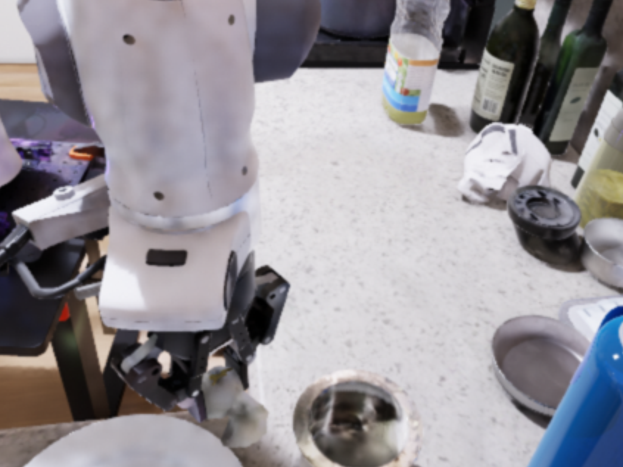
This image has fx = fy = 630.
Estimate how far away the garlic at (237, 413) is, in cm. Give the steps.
Real size ≈ 6.5 cm
Endpoints: (213, 367), (253, 443)
Apparent size = √((253 - 213)² + (443 - 367)²) = 86 px
Depth = focal length · real size / apparent size = 630 · 6.5 / 86 = 47.6 cm
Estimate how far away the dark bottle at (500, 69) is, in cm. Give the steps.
Real size ≈ 8.7 cm
Endpoints: (481, 64), (531, 79)
Apparent size = √((531 - 481)² + (79 - 64)²) = 52 px
Depth = focal length · real size / apparent size = 630 · 8.7 / 52 = 105.4 cm
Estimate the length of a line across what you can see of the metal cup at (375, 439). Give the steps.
Real size ≈ 11.0 cm
Endpoints: (300, 450), (423, 433)
Apparent size = √((423 - 300)² + (450 - 433)²) = 124 px
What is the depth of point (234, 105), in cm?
31.2
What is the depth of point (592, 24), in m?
0.96
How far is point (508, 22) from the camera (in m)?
1.01
